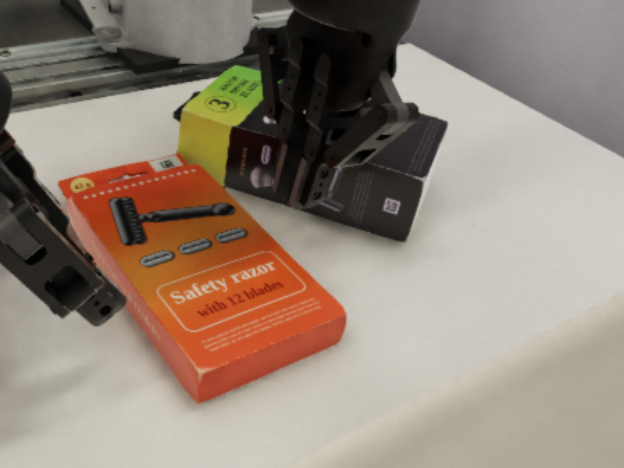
Q: Guess how far the orange razor box at x=227, y=264 is from the lens.
Options: 0.432m | 0.215m
A: 0.432m
Q: What is the depth value of pixel x=238, y=102?
Options: 0.540m | 0.253m | 0.119m
A: 0.540m
Q: is the camera less than 0.4m away from pixel x=216, y=134
Options: No | Yes
A: No
Q: How far are the orange razor box at x=227, y=264 and pixel x=238, y=102 from each other?
Options: 0.331m | 0.161m
A: 0.161m
Q: Which is farther away in this picture, pixel x=510, y=54 or pixel x=284, y=454?
Options: pixel x=510, y=54 | pixel x=284, y=454
A: pixel x=510, y=54
Q: Estimate the distance from the camera to pixel x=325, y=328.
Options: 1.919m | 0.412m | 0.191m | 0.889m
A: 0.412m
